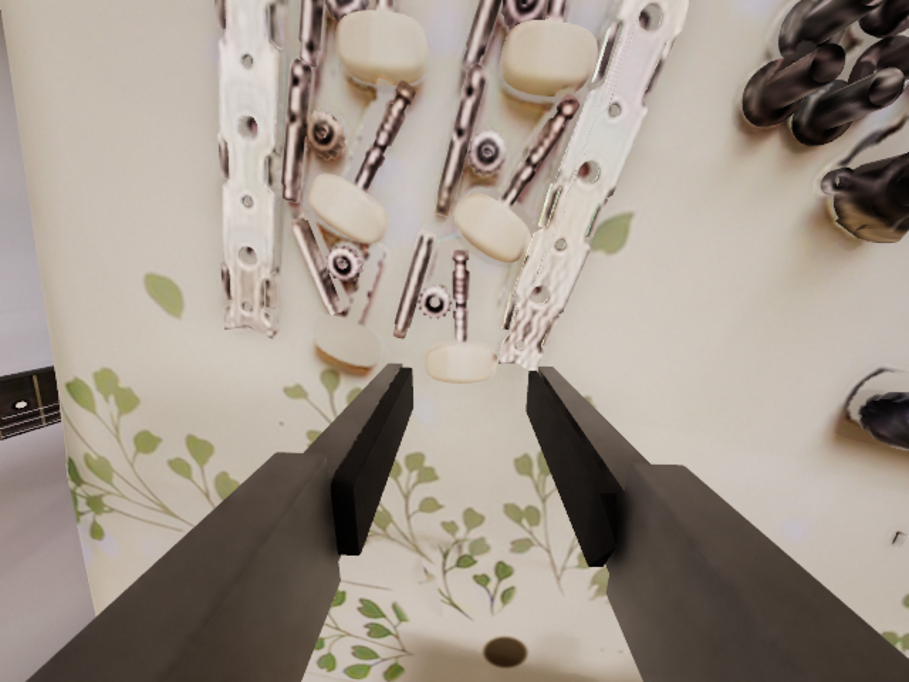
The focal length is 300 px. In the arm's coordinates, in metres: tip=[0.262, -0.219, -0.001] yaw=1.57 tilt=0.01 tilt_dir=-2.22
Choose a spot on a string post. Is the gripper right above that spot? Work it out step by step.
String post: pixel (425, 246)
Spot straight below the gripper: (469, 373)
Error right in the image ≈ -0.014 m
Error up in the image ≈ 0.038 m
Image right, in the arm's axes = (cos(yaw), sin(yaw)) = (cos(1.57), sin(1.57)) = (0.001, 1.000)
Image up, in the arm's axes = (-sin(yaw), cos(yaw)) = (-1.000, 0.001)
Move = error right × image right + error up × image up = -0.014 × (0.001, 1.000) + 0.038 × (-1.000, 0.001) = (-0.038, -0.014) m
Goal = tip + move = (0.262, -0.219) + (-0.038, -0.014) = (0.224, -0.233) m
Length of the move = √((-0.038)² + (-0.014)²) = 0.040 m
Lined up (within 0.02 m)? 0.040 ≥ 0.02, so no
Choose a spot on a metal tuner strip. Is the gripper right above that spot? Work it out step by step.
Metal tuner strip: pixel (635, 74)
Spot straight below the gripper: (469, 373)
Error right in the image ≈ 0.040 m
Error up in the image ≈ 0.080 m
Image right, in the arm's axes = (cos(yaw), sin(yaw)) = (cos(1.57), sin(1.57)) = (0.001, 1.000)
Image up, in the arm's axes = (-sin(yaw), cos(yaw)) = (-1.000, 0.001)
Move = error right × image right + error up × image up = 0.040 × (0.001, 1.000) + 0.080 × (-1.000, 0.001) = (-0.080, 0.040) m
Goal = tip + move = (0.262, -0.219) + (-0.080, 0.040) = (0.182, -0.179) m
Length of the move = √((-0.080)² + 0.040²) = 0.089 m
Lined up (within 0.02 m)? 0.089 ≥ 0.02, so no
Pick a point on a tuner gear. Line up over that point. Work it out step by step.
Tuner gear: pixel (494, 161)
Spot straight below the gripper: (469, 373)
Error right in the image ≈ 0.005 m
Error up in the image ≈ 0.060 m
Image right, in the arm's axes = (cos(yaw), sin(yaw)) = (cos(1.57), sin(1.57)) = (0.001, 1.000)
Image up, in the arm's axes = (-sin(yaw), cos(yaw)) = (-1.000, 0.001)
Move = error right × image right + error up × image up = 0.005 × (0.001, 1.000) + 0.060 × (-1.000, 0.001) = (-0.060, 0.005) m
Goal = tip + move = (0.262, -0.219) + (-0.060, 0.005) = (0.202, -0.214) m
Length of the move = √((-0.060)² + 0.005²) = 0.060 m
Lined up to begin with (within 0.02 m)? 0.060 ≥ 0.02, so no
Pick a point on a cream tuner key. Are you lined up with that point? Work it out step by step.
Cream tuner key: pixel (455, 368)
Spot straight below the gripper: (469, 373)
Error right in the image ≈ -0.005 m
Error up in the image ≈ 0.001 m
Image right, in the arm's axes = (cos(yaw), sin(yaw)) = (cos(1.57), sin(1.57)) = (0.001, 1.000)
Image up, in the arm's axes = (-sin(yaw), cos(yaw)) = (-1.000, 0.001)
Move = error right × image right + error up × image up = -0.005 × (0.001, 1.000) + 0.001 × (-1.000, 0.001) = (-0.001, -0.005) m
Goal = tip + move = (0.262, -0.219) + (-0.001, -0.005) = (0.261, -0.224) m
Length of the move = √((-0.001)² + (-0.005)²) = 0.005 m
Lined up (within 0.02 m)? 0.005 < 0.02, so yes
